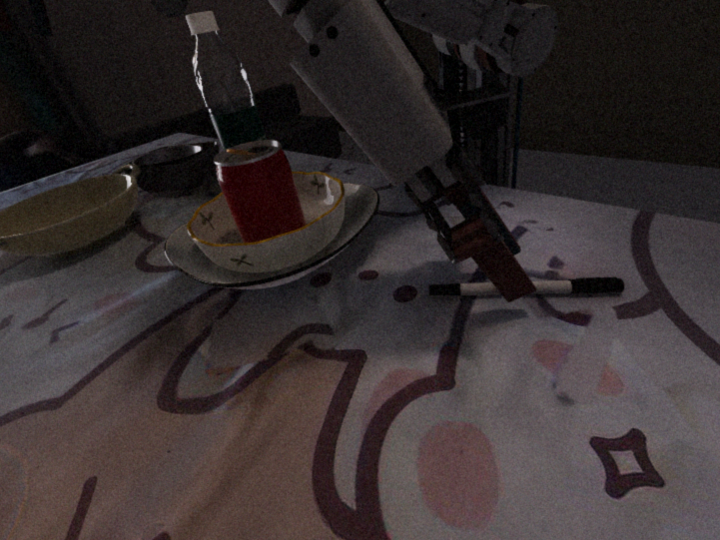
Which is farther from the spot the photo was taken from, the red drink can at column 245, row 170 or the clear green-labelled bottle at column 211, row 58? clear green-labelled bottle
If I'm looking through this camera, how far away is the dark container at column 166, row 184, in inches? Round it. 22
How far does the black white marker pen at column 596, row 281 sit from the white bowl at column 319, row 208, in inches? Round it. 10
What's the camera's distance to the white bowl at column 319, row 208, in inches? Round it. 15
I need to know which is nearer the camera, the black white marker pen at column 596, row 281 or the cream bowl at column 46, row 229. black white marker pen
